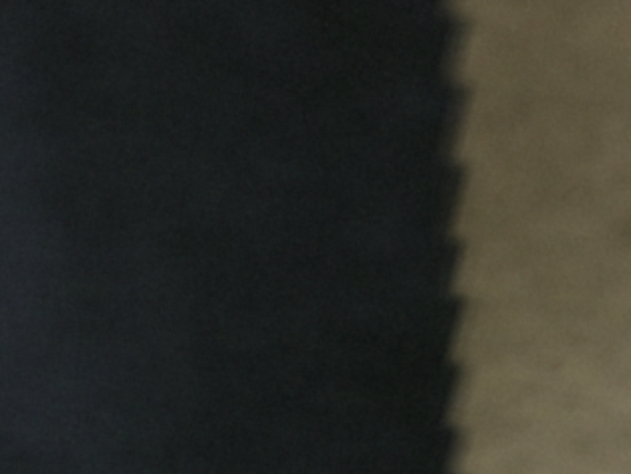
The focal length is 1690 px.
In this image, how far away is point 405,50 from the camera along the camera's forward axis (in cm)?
8.5

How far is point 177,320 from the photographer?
9.3 centimetres

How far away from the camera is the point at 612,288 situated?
95 mm

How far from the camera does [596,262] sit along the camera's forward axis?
94 mm

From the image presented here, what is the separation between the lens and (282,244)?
9.1cm

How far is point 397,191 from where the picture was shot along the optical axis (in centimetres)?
8.9

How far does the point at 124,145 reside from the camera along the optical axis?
8.6 centimetres

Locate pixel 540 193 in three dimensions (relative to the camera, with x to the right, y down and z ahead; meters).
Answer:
(0.012, -0.002, 0.090)

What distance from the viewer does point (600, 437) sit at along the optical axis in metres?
0.101

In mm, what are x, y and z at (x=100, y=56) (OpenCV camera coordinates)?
(-11, -9, 83)

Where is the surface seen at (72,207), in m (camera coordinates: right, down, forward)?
(-0.013, -0.002, 0.088)

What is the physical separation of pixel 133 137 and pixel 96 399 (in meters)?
0.017

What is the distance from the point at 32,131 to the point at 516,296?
1.12 inches

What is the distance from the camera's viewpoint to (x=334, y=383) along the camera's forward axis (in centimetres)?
9.7
